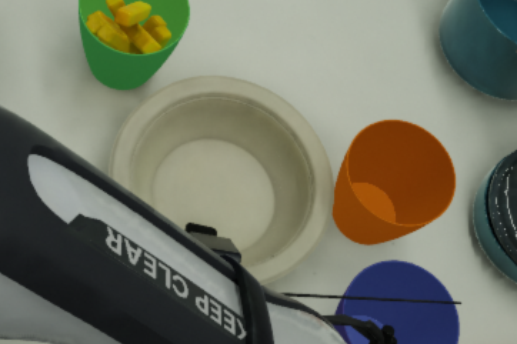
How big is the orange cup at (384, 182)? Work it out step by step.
Actual span: about 8.1 cm
Endpoints: (335, 182), (455, 182)
Apparent span = 455 - 335 = 120 px
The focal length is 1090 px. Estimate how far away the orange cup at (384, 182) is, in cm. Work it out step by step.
Depth = focal length * actual span / apparent span = 1090 * 8.1 / 120 = 73.6 cm
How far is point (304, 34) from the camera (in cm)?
86.6
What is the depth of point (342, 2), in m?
0.887
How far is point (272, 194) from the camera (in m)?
0.798
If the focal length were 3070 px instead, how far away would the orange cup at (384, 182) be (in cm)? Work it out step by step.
Depth = focal length * actual span / apparent span = 3070 * 8.1 / 120 = 207.2 cm
